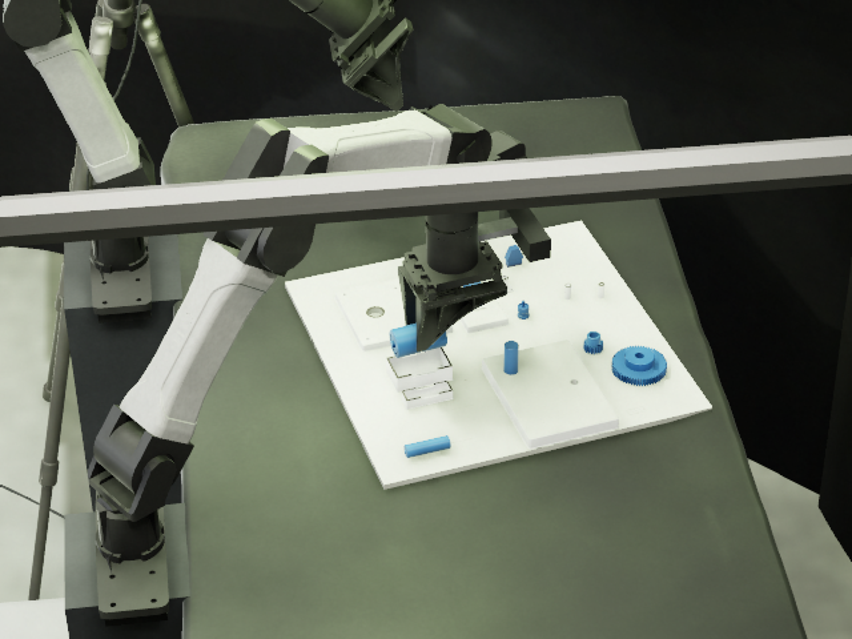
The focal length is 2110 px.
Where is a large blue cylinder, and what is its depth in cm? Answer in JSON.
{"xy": [405, 342], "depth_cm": 233.9}
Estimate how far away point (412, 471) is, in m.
2.26
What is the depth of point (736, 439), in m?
2.31
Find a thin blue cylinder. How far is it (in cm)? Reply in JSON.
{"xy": [445, 443], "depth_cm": 228.0}
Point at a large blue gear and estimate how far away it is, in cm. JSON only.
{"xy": [638, 364], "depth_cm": 237.2}
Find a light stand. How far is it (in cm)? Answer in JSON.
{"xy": [61, 346], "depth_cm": 291.7}
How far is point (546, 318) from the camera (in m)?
2.47
